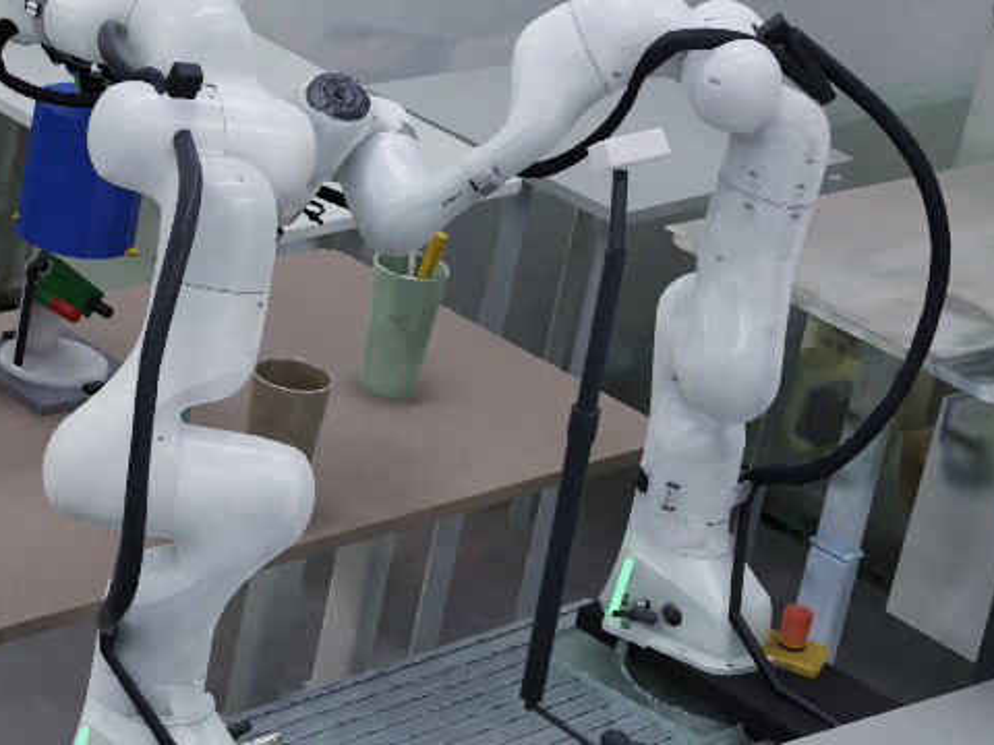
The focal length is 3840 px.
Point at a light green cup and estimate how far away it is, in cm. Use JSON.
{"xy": [390, 350], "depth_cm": 449.7}
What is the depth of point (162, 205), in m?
3.613
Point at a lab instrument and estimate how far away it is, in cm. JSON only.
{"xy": [56, 371], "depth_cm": 435.0}
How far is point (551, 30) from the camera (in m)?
4.087
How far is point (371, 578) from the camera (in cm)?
473.5
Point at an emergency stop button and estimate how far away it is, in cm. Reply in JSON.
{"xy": [781, 650], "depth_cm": 431.5}
